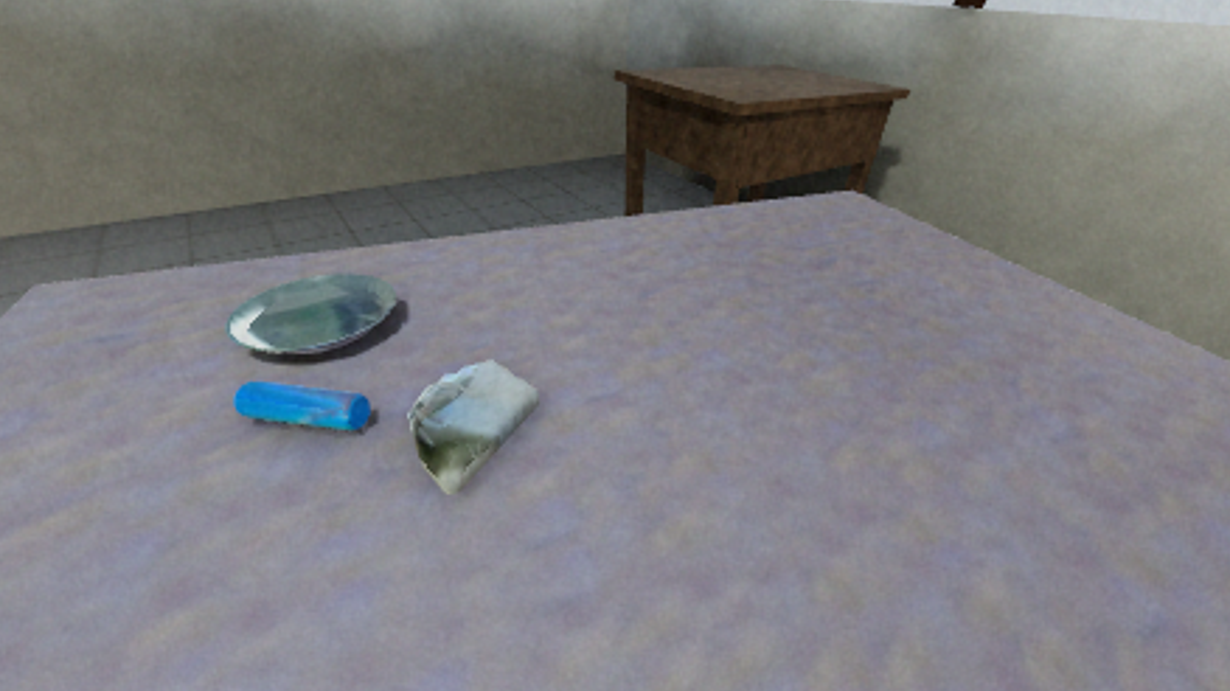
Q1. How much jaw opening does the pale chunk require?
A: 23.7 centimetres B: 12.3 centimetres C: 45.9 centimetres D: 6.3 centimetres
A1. D

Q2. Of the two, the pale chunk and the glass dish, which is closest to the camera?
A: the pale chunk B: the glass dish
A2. A

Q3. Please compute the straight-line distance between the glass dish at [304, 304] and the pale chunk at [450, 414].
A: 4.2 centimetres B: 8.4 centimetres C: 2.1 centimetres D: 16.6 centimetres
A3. D

